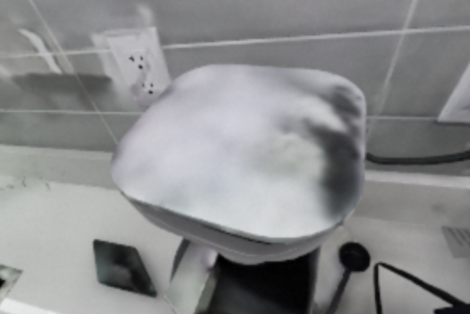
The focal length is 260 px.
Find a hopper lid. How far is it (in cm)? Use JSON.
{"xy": [263, 173], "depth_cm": 10.4}
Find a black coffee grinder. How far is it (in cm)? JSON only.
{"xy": [275, 289], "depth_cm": 18.0}
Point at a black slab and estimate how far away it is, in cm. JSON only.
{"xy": [133, 277], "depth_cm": 41.3}
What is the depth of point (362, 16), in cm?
23.9
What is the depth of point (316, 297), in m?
0.365
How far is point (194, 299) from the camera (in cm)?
16.5
